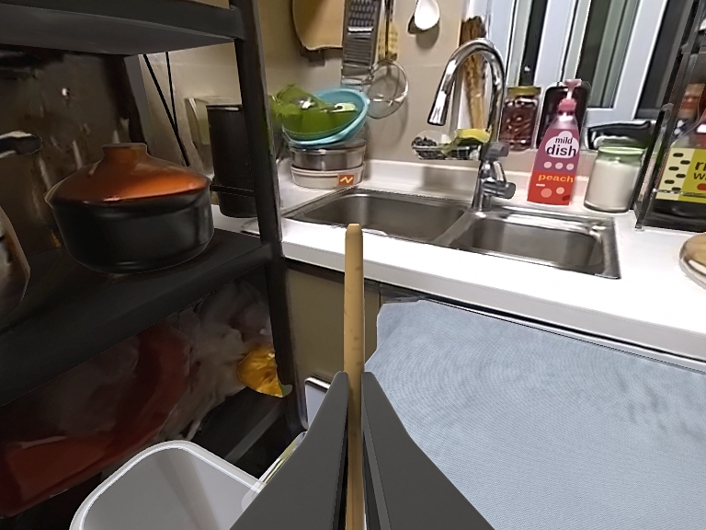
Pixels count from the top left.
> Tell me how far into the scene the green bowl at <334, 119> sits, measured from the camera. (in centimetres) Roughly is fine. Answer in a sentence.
Measured from the camera, the green bowl at <334, 119> is 102 cm away.
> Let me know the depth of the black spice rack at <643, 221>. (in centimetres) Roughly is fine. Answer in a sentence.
The black spice rack at <643, 221> appears at a camera distance of 79 cm.
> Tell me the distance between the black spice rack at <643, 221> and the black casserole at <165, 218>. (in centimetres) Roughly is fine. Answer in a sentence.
The estimated distance from the black casserole at <165, 218> to the black spice rack at <643, 221> is 93 cm.
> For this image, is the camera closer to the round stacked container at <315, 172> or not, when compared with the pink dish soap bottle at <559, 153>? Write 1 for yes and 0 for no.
0
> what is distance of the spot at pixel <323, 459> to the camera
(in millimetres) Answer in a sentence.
Relative to the camera, the spot at pixel <323, 459> sits at a depth of 65 mm.
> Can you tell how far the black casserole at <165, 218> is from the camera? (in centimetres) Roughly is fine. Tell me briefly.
The black casserole at <165, 218> sits 58 cm from the camera.
